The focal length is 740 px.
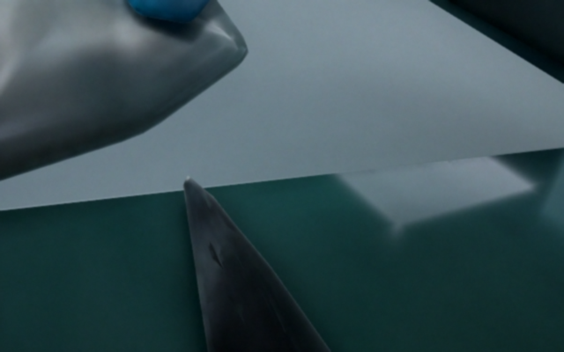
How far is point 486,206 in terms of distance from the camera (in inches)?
10.49

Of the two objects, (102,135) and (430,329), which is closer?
(430,329)

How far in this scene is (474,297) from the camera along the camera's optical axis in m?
0.220

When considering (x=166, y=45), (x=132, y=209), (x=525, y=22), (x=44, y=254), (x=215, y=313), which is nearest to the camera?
(x=215, y=313)

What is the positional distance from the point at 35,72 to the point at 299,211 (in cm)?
10.2

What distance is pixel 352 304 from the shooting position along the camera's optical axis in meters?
0.208

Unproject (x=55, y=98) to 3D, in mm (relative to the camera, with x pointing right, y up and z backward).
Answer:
(-74, 26, -243)

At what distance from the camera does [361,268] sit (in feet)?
0.729

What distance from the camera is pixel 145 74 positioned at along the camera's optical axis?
26.6 cm

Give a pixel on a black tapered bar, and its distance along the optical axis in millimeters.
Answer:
[237,283], 186 millimeters

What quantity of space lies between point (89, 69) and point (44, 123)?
0.120 ft

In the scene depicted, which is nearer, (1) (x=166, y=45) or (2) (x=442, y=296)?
(2) (x=442, y=296)

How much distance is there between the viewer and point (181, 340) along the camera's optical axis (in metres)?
0.185

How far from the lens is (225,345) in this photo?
0.561ft

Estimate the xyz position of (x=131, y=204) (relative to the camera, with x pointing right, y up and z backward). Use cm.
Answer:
(-4.7, -0.9, -23.0)

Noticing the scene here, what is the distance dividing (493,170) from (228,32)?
123 millimetres

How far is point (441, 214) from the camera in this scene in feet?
0.841

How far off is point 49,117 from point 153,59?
5.5 cm
